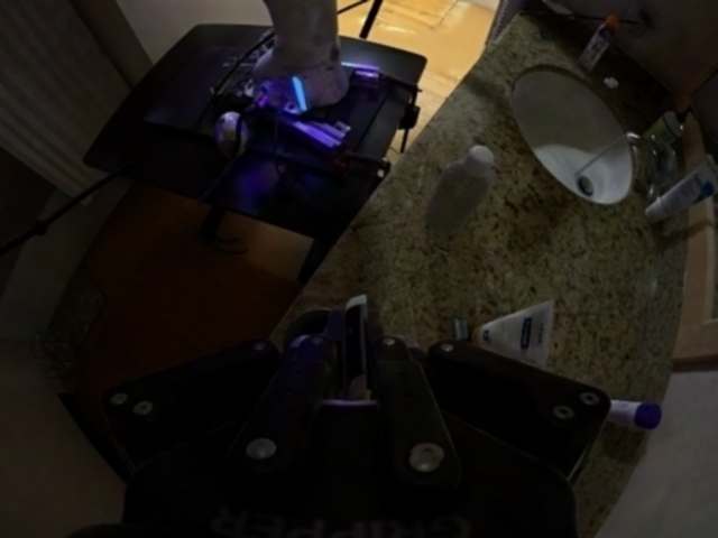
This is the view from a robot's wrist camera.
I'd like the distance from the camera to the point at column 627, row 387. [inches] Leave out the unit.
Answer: 14.3
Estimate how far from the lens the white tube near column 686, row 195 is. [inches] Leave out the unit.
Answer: 13.1
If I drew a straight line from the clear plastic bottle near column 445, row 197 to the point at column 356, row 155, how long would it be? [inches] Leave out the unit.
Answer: 11.4
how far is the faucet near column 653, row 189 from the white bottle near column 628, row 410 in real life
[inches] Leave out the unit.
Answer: 19.0
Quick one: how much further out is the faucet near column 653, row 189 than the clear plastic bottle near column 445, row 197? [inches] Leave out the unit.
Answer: 4.2
